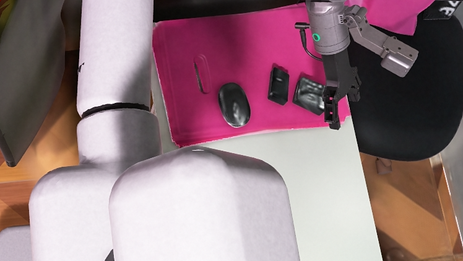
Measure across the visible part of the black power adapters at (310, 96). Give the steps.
Actual size ≈ 5.8 cm
Endpoints: (305, 109), (316, 82)
Apparent size = √((316 − 305)² + (109 − 82)²) = 29 px
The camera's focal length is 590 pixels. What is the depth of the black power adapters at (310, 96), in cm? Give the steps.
Distance = focal length × actual size ÷ apparent size = 590 × 5.8 ÷ 29 = 118.0 cm
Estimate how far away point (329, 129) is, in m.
1.247
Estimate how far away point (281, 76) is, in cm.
121.2
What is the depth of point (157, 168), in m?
0.448
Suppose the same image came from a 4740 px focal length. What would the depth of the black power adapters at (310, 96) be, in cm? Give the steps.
Distance = focal length × actual size ÷ apparent size = 4740 × 5.8 ÷ 29 = 948.0 cm
